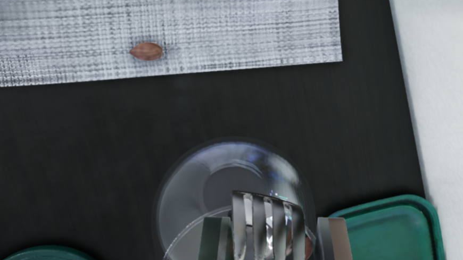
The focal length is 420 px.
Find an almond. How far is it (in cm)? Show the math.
Pixel: (143, 49)
Opposite edges: (129, 51), (162, 51)
Size in the image = 162 - 129 = 33 px
Actual size ≈ 1.9 cm
Depth = focal length * actual size / size in the image = 420 * 1.9 / 33 = 24.2 cm
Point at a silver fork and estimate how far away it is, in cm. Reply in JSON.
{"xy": [249, 207], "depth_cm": 15.4}
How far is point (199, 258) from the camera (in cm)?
10.7
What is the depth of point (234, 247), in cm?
9.9
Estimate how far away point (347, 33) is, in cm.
27.2
